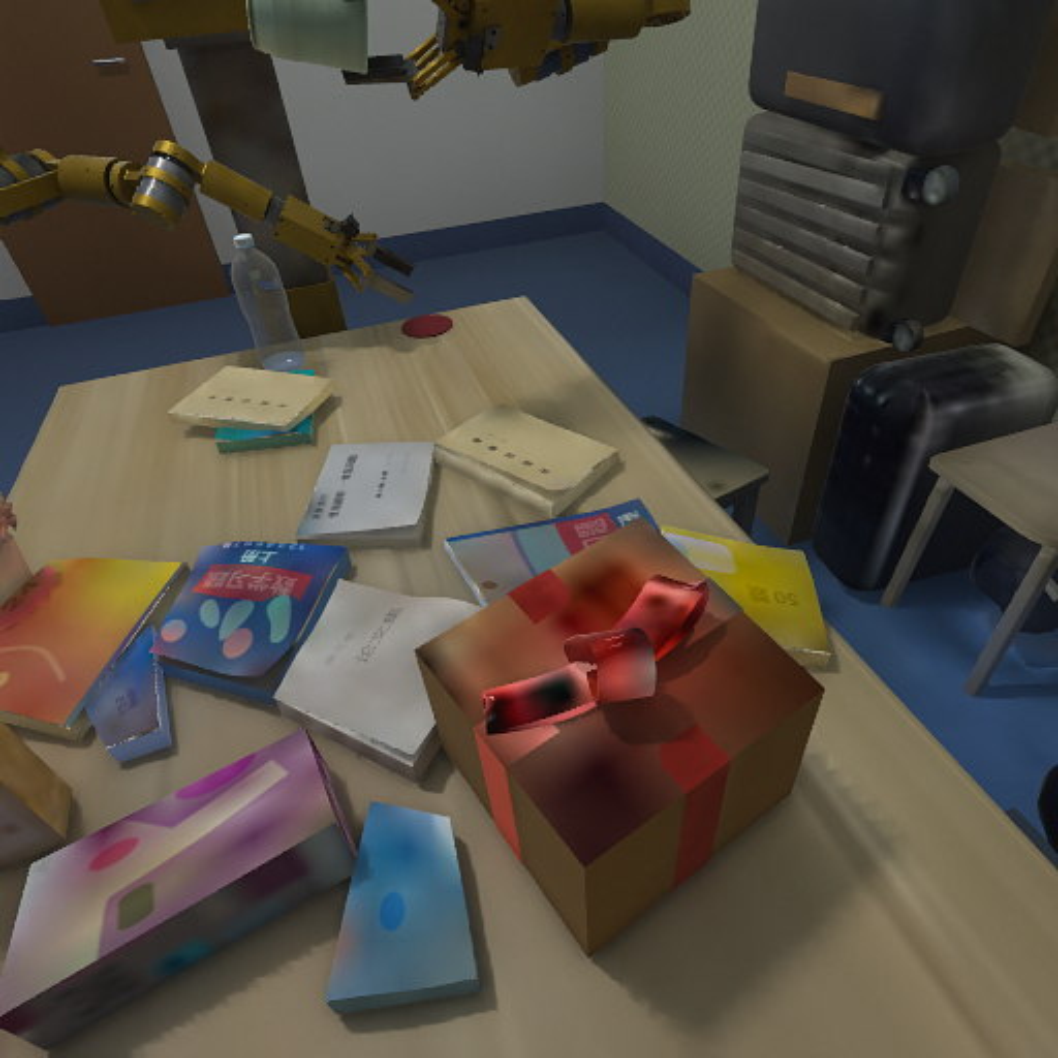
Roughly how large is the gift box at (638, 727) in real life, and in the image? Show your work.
Physical size ≈ 22.4 cm
Opposite edges: (533, 577), (723, 847)
Size in pixels = √((723 - 533)² + (847 - 577)²) = 330 px
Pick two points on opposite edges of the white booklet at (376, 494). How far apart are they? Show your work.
Physical size ≈ 14.1 cm
Opposite edges: (312, 494), (429, 494)
Size in pixels = 429 - 312 = 117 px
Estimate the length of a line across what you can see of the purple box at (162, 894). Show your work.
Physical size ≈ 10.9 cm
Opposite edges: (119, 820), (200, 960)
Size in pixels = √((200 - 119)² + (960 - 820)²) = 162 px
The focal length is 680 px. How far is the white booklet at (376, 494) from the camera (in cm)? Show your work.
Depth = focal length · physical size / size in pixels = 680 · 14.1 / 117 = 81.9 cm
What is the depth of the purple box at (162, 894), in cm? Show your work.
Depth = focal length · physical size / size in pixels = 680 · 10.9 / 162 = 45.8 cm
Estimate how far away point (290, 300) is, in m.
1.35
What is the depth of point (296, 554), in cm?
71.1
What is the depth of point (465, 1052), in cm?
39.5
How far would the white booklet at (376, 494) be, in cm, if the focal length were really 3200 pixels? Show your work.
Depth = focal length · physical size / size in pixels = 3200 · 14.1 / 117 = 385.6 cm
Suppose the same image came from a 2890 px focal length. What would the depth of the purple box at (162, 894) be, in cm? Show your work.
Depth = focal length · physical size / size in pixels = 2890 · 10.9 / 162 = 194.5 cm
